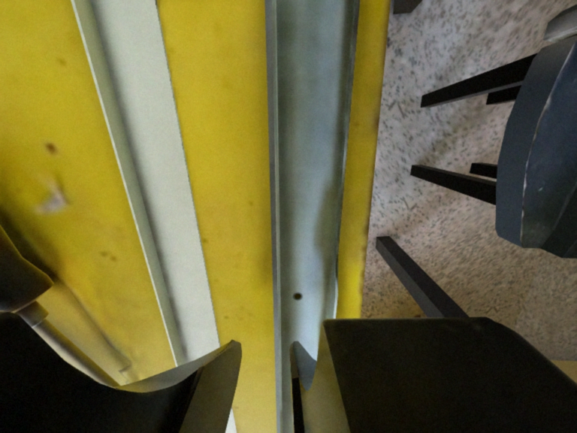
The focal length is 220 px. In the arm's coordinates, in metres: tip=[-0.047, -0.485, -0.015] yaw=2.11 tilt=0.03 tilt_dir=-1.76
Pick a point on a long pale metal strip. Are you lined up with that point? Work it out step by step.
Long pale metal strip: at (117, 30)
Going straight down, the gripper lands at: (269, 304)
Offset right in the picture ~ -0.060 m
Offset up in the picture ~ 0.147 m
Picture right, in the arm's axes = (cos(yaw), sin(yaw)) = (cos(2.11), sin(2.11)) = (-0.513, 0.858)
Picture up, in the arm's axes = (-sin(yaw), cos(yaw)) = (-0.858, -0.513)
Move = offset right * picture right + offset up * picture up = -0.060 * (-0.513, 0.858) + 0.147 * (-0.858, -0.513) = (-0.095, -0.127) m
Target = tip + move = (-0.047, -0.485) + (-0.095, -0.127) = (-0.142, -0.612) m
Distance to move = sqrt((-0.095)**2 + (-0.127)**2) = 0.159 m
Lined up (within 0.02 m)? 0.159 >= 0.02, so no
